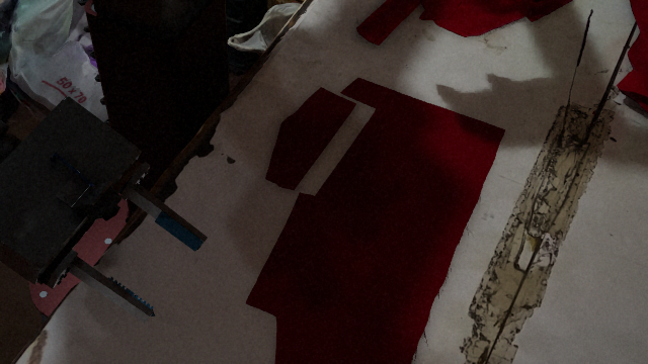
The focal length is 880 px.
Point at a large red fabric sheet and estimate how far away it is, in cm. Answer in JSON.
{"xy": [418, 175], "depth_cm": 103.6}
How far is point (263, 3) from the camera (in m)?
2.137
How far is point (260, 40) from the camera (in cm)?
161.4
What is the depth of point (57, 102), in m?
1.982
